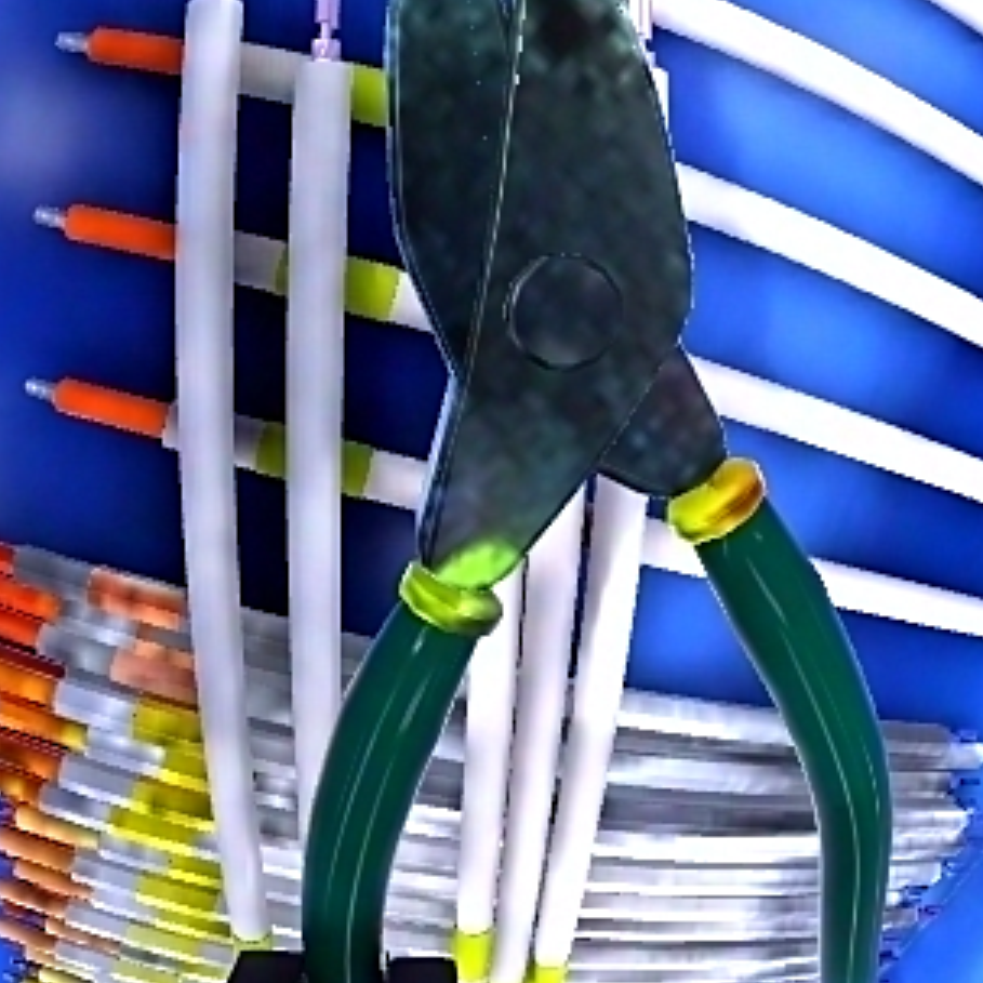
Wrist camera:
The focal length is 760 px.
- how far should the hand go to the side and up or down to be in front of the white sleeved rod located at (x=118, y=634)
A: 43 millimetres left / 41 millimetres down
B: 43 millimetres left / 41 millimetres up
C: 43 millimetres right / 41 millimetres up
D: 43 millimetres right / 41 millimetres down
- B
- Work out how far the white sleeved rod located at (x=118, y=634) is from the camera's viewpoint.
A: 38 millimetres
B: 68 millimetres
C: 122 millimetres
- C
